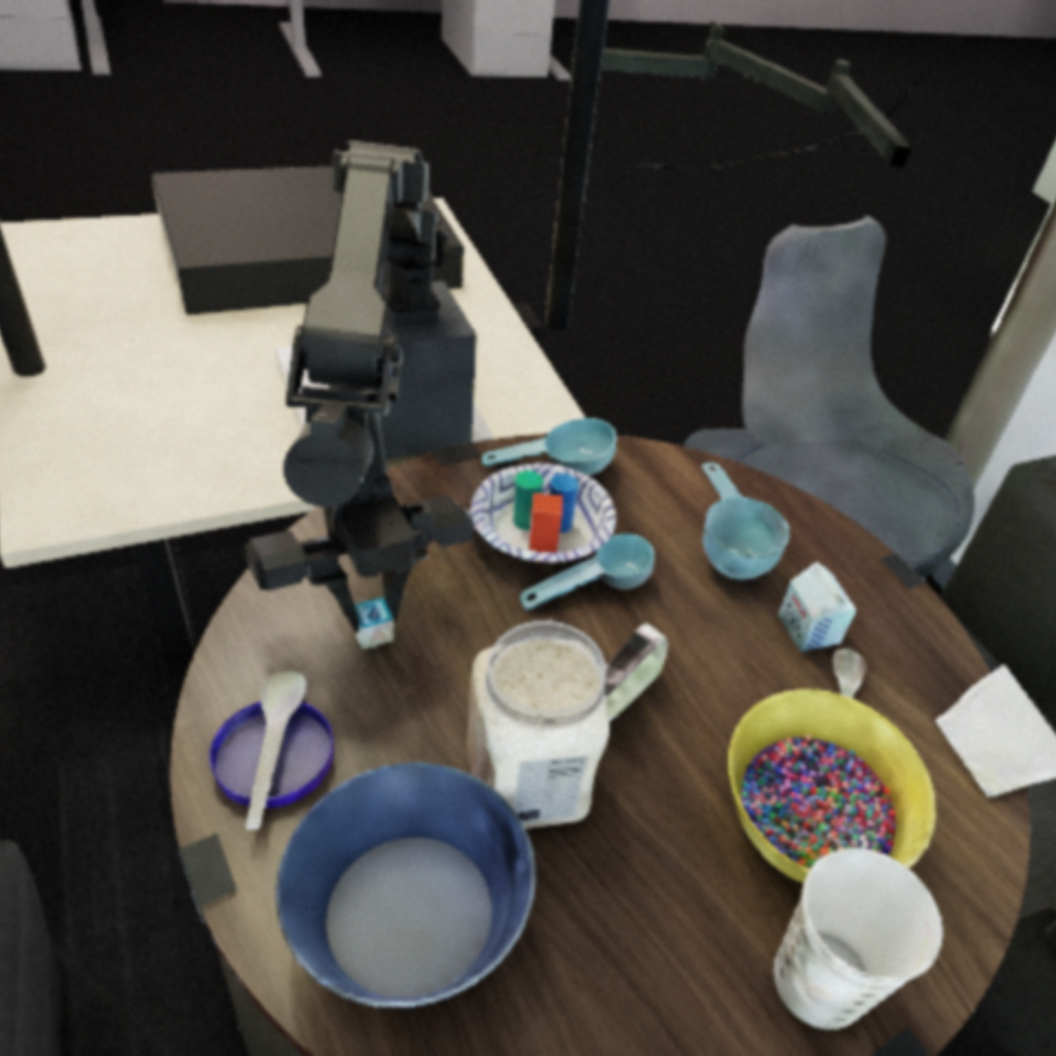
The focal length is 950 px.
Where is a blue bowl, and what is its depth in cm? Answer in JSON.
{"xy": [370, 859], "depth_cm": 72.9}
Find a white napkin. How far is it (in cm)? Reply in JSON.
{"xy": [995, 746], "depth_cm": 90.9}
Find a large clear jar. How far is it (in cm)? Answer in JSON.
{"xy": [537, 760], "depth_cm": 69.8}
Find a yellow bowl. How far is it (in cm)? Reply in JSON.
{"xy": [810, 713], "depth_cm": 85.1}
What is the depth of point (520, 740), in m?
0.686
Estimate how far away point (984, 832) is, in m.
0.842
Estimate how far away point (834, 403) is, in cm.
238.5
